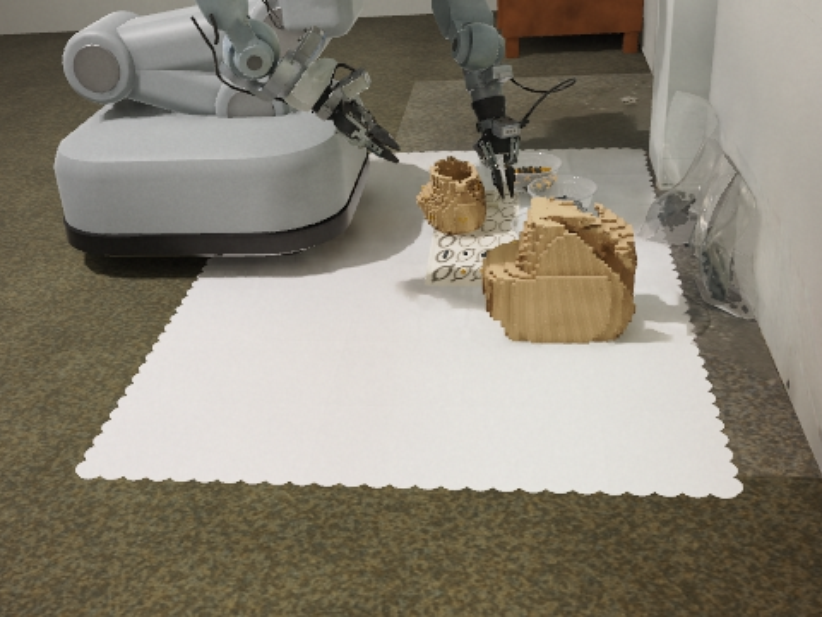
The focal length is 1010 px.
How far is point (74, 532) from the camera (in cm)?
135.0
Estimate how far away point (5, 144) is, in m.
2.934
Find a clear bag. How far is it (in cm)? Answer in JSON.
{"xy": [675, 213], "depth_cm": 195.5}
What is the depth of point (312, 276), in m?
1.989
